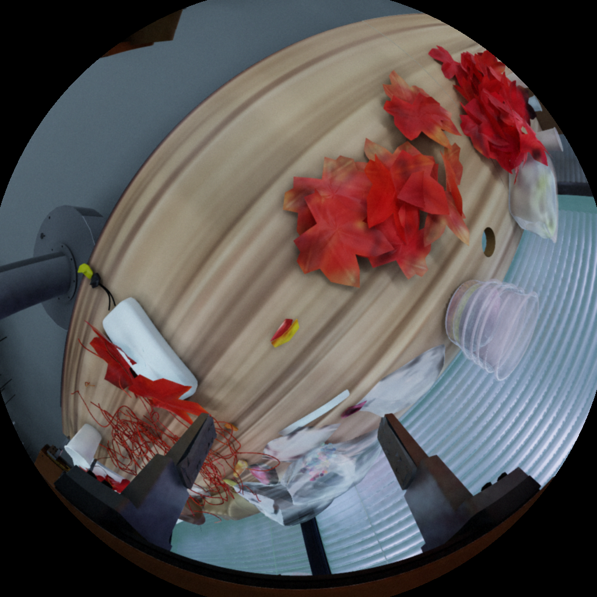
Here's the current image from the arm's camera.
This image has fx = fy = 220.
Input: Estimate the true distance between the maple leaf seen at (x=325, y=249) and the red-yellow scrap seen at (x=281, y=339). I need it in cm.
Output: 12.0cm
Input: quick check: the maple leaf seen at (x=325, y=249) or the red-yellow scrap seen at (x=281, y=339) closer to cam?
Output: the maple leaf
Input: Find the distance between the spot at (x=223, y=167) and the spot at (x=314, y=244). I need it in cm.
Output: 13.8cm
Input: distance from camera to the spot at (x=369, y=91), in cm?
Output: 19.3cm
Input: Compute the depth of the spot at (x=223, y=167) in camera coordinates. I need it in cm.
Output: 20.2cm
